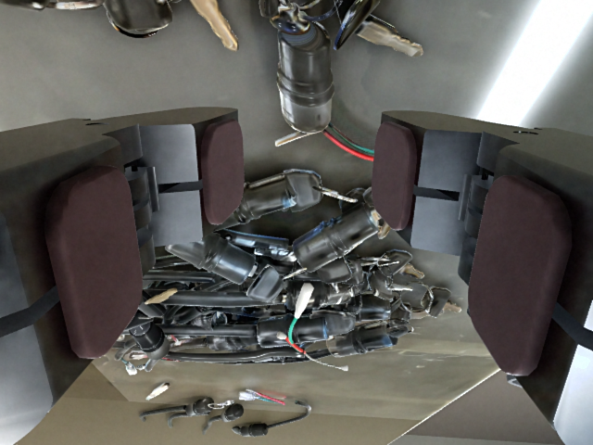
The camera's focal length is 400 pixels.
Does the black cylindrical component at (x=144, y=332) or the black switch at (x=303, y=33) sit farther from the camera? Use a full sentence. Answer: Checking the black cylindrical component at (x=144, y=332) against the black switch at (x=303, y=33), the farther from the camera turns out to be the black cylindrical component.
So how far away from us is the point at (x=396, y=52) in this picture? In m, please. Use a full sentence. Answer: Along the camera's viewing axis, the point at (x=396, y=52) is 0.18 metres out.
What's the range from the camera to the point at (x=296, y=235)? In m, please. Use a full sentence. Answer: The point at (x=296, y=235) is at a depth of 0.29 metres.
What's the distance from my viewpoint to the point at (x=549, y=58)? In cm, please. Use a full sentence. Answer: The point at (x=549, y=58) is at a depth of 18 centimetres.
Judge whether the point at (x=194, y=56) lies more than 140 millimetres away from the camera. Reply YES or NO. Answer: YES
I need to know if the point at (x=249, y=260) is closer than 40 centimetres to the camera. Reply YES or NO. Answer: YES
